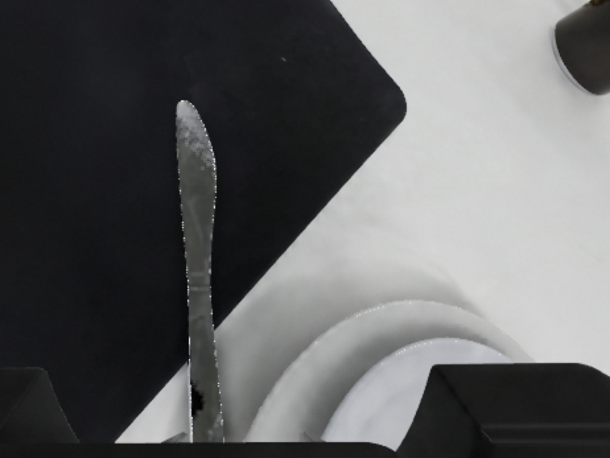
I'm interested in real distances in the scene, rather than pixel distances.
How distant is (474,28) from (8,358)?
415 millimetres

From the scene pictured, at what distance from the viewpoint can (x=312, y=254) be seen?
252mm

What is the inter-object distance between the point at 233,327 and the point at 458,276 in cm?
16.5

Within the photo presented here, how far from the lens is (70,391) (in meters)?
0.170

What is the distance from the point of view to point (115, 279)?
0.188m

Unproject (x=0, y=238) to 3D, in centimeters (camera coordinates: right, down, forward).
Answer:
(-13.3, 0.4, 16.6)

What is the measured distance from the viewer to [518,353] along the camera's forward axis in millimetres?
283

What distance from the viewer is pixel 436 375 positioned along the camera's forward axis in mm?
54

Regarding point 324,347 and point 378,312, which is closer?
point 324,347

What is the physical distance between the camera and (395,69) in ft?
1.064

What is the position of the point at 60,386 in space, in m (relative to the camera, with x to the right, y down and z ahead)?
(-0.104, 0.066, 0.168)

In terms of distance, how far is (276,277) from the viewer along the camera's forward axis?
0.775ft

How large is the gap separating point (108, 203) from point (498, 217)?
0.278 meters

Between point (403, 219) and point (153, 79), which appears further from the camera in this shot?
point (403, 219)

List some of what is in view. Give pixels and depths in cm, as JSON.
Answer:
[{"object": "knife", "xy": [192, 130], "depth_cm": 22.2}]

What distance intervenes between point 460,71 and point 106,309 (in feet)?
1.056

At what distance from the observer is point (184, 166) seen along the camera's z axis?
0.215 metres

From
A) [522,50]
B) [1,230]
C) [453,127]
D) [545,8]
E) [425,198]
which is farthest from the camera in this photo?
[545,8]
